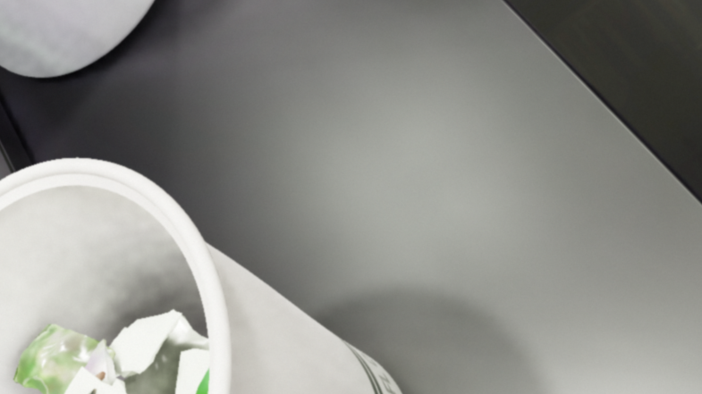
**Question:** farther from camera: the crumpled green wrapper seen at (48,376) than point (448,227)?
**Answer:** No.

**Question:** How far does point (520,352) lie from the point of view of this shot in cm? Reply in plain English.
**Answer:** Somewhere near 27.3 cm.

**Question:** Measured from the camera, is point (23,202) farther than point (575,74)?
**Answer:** No.

